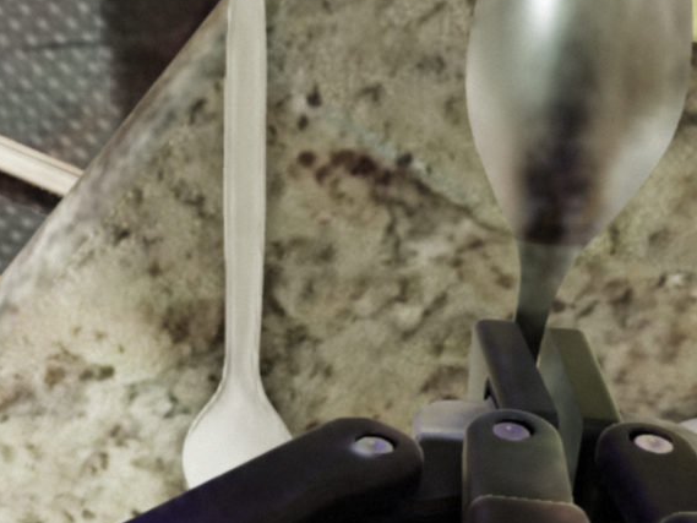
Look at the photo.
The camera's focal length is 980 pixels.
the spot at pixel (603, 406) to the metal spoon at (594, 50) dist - 2 inches
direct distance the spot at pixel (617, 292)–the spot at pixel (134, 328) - 6 inches
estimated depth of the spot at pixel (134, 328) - 12 inches
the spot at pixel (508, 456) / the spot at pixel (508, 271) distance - 7 inches
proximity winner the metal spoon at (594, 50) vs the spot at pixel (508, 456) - The spot at pixel (508, 456)
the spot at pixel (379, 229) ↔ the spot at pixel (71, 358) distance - 4 inches
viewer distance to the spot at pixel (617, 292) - 12 inches
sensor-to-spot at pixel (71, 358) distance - 12 inches
